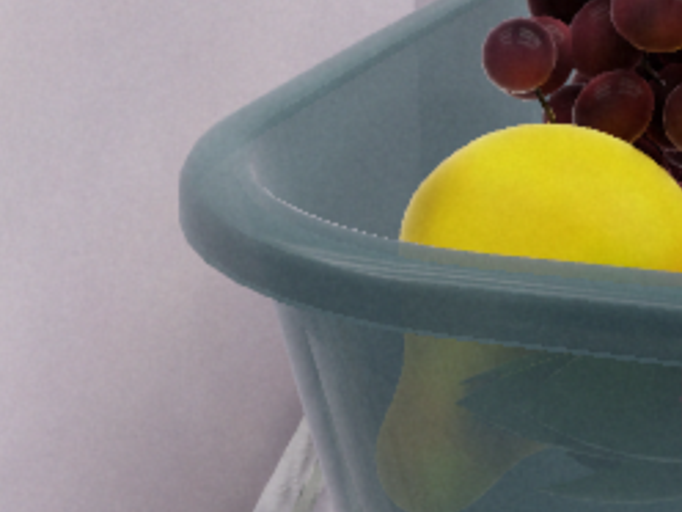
Pick the farther one: the spot at pixel [589, 56] or the spot at pixel [554, 191]. Reply in plain English.
Answer: The spot at pixel [589, 56].
Please tell me the depth of the spot at pixel [551, 17] as seen from the camera. Reply in plain English.
Answer: I'd estimate 39.0 cm.
Let me check the distance from the spot at pixel [551, 17] to the spot at pixel [589, 56]. Reply in plain English.
Answer: It comes to 1.5 cm.
How far is the spot at pixel [493, 169] from where the picture was taken? Reply in plain English.
Answer: Somewhere near 31.8 cm.
From where the camera stands, is the spot at pixel [477, 163] or the spot at pixel [292, 452] closer? Reply in plain English.
Answer: The nearer one is the spot at pixel [477, 163].
Find the depth of the spot at pixel [589, 221]. Reply in plain English.
Answer: I'd say 30.7 cm.
